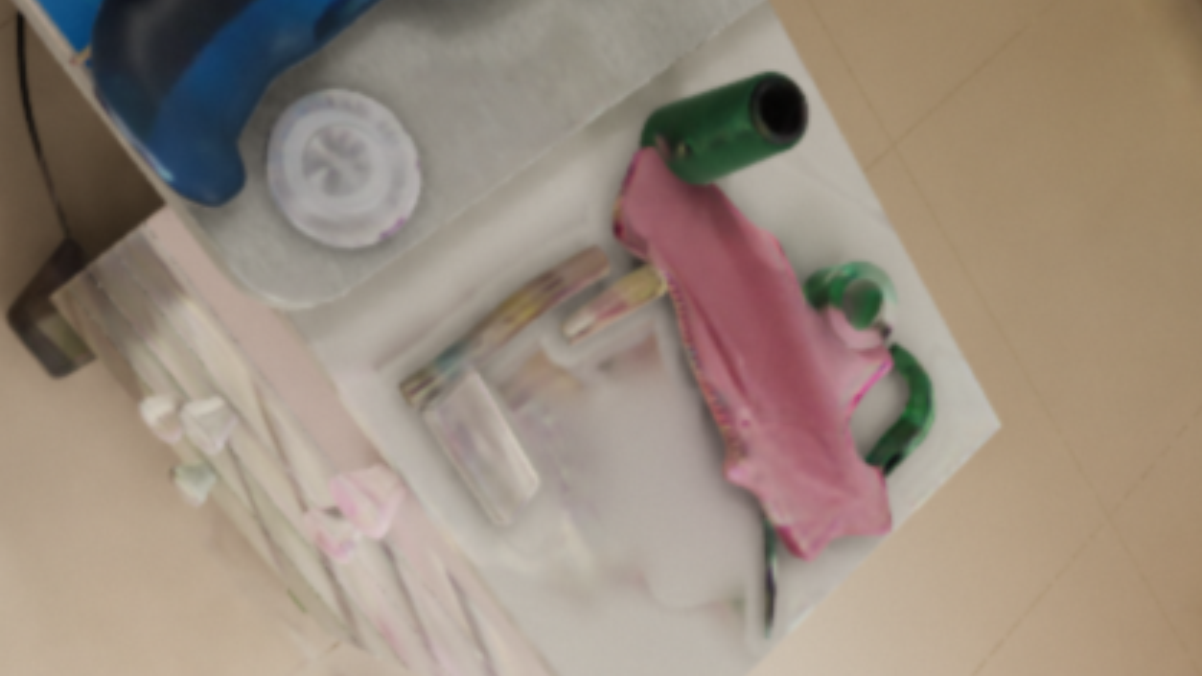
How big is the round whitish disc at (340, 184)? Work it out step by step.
Real size ≈ 6.9 cm
Edge pixels: (340, 89), (340, 246)
Size in the image = 246 − 89 = 157 px
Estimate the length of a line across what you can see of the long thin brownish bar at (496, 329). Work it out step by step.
Real size ≈ 13.1 cm
Edge pixels: (403, 398), (603, 251)
Size in the image = √((603 − 403)² + (398 − 251)²) = 248 px
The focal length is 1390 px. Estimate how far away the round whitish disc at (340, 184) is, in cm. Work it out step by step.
Depth = focal length × real size ÷ size in the image = 1390 × 6.9 ÷ 157 = 61.1 cm
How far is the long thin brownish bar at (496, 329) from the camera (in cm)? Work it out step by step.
Depth = focal length × real size ÷ size in the image = 1390 × 13.1 ÷ 248 = 73.4 cm
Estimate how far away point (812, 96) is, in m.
0.81
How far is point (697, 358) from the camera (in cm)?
75.5
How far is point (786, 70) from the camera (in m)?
0.80
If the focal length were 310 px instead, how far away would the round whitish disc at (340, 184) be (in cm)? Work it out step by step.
Depth = focal length × real size ÷ size in the image = 310 × 6.9 ÷ 157 = 13.6 cm
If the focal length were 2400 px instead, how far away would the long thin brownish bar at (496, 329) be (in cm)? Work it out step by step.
Depth = focal length × real size ÷ size in the image = 2400 × 13.1 ÷ 248 = 126.8 cm
